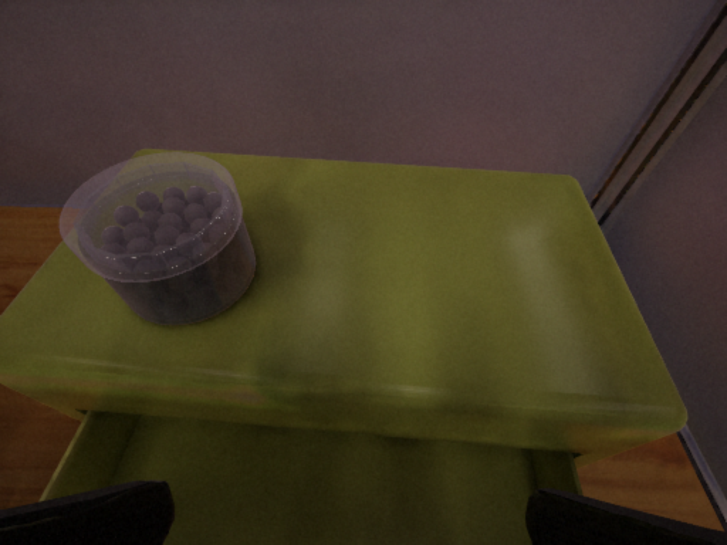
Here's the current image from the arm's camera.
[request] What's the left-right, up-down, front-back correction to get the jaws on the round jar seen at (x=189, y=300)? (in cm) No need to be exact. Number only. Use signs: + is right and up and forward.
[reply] [-6, +2, +6]
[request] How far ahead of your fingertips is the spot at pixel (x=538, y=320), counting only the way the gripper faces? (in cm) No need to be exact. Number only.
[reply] 8
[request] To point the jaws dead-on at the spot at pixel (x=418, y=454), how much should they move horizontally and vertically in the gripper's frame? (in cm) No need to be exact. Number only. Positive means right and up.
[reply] [+4, -10]
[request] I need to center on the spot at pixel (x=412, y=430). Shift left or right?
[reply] right
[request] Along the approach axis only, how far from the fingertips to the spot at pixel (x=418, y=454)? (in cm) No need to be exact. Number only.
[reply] 10
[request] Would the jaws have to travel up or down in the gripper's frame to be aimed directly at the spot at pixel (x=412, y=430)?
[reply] down
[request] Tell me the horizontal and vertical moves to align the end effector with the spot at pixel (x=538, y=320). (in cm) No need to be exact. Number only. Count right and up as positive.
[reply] [+8, +0]
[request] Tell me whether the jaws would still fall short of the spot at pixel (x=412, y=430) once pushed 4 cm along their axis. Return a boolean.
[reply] true
